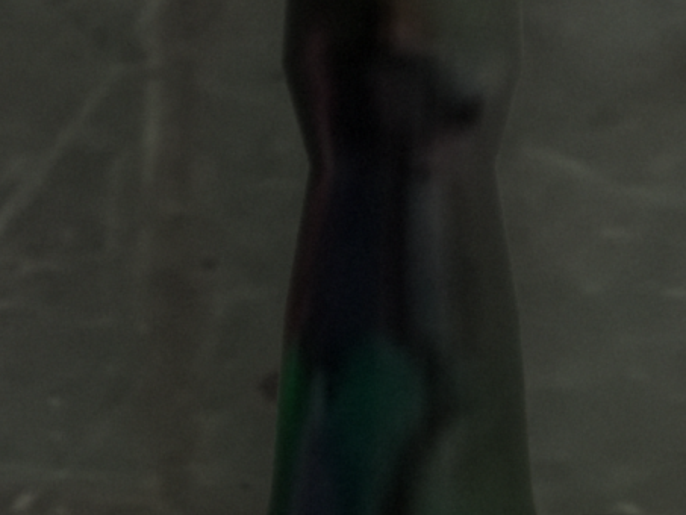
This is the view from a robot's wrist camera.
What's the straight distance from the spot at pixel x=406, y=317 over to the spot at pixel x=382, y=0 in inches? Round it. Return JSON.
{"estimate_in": 1}
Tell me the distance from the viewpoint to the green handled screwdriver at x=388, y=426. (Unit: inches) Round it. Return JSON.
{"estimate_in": 5}
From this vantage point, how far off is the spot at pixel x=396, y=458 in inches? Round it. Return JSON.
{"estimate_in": 5}
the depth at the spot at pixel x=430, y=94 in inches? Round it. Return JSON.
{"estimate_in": 5}
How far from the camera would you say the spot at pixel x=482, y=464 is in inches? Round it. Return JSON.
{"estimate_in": 5}
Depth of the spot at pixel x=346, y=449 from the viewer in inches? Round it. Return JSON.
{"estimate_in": 5}
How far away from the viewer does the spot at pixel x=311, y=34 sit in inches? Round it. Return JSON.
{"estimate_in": 5}
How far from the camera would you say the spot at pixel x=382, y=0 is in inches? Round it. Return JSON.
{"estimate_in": 5}
